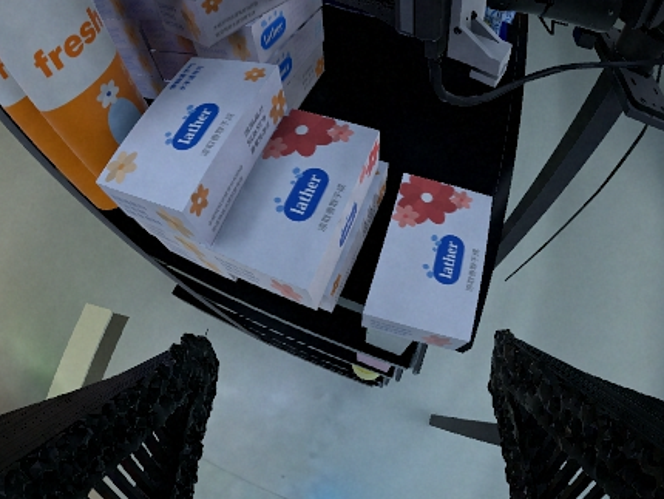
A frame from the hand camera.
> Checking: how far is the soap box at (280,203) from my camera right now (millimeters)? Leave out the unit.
175
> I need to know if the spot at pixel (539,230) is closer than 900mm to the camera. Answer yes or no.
no
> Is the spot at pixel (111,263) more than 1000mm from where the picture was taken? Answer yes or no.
yes
